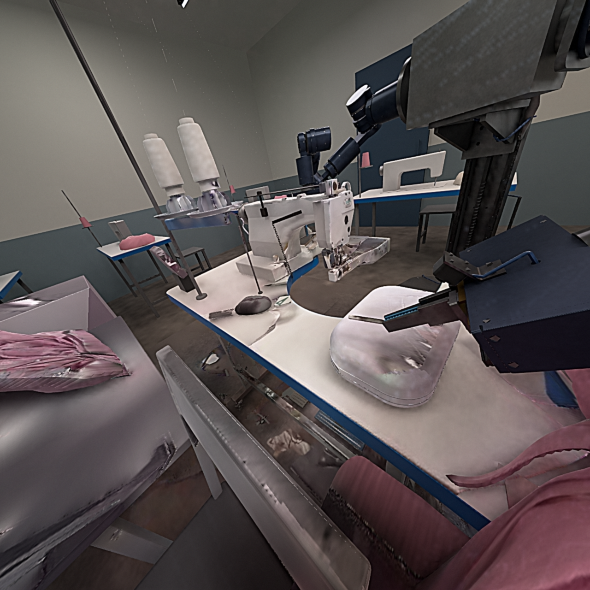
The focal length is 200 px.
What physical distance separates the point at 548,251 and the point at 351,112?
971mm

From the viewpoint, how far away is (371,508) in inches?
9.55

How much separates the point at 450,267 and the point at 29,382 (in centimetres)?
94.6

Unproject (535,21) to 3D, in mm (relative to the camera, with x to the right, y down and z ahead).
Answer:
(474, -539, 395)

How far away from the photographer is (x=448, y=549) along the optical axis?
208mm

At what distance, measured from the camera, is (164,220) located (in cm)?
59.3

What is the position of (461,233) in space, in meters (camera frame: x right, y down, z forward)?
(0.734, -0.273, 0.883)

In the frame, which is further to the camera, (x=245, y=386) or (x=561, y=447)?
(x=245, y=386)

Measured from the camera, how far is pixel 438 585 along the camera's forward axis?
169 millimetres

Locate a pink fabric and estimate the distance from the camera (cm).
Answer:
(83, 361), 59.6 cm

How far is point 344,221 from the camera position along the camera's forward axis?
55.3 cm

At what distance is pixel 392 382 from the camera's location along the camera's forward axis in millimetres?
258

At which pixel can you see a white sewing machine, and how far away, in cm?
[272,262], 75.8 cm

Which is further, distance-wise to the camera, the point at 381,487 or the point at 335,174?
the point at 335,174

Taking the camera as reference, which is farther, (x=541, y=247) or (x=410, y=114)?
(x=410, y=114)

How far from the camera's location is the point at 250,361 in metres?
1.152

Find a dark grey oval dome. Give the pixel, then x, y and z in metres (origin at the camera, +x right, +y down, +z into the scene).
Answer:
(248, 309), at (-0.129, 0.040, 0.558)

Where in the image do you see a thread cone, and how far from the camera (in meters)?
(162, 155), 0.461 meters

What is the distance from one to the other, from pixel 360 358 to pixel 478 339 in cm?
15.7

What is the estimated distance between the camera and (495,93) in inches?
18.62

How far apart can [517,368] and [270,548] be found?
565 mm

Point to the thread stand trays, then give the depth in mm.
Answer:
[206,213], 422 mm
